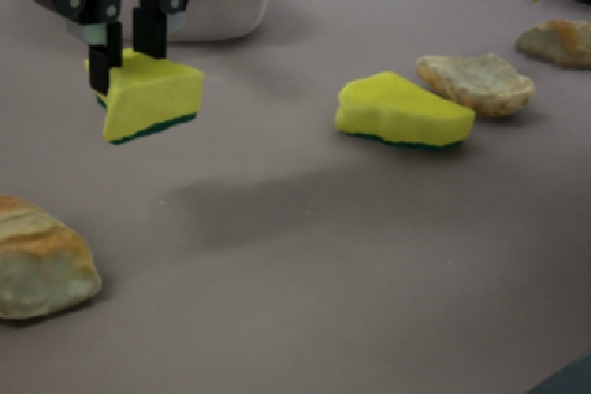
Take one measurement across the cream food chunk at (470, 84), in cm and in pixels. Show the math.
Real size ~ 7.4 cm
Edges: (429, 84), (533, 84)
Apparent size = 533 - 429 = 104 px
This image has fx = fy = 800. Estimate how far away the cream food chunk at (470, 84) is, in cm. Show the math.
Depth = focal length * real size / apparent size = 800 * 7.4 / 104 = 56.9 cm
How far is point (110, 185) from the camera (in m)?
0.439
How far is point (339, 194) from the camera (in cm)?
45.1
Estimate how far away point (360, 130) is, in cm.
52.2
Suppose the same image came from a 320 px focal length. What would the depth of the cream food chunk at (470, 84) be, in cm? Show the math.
Depth = focal length * real size / apparent size = 320 * 7.4 / 104 = 22.8 cm
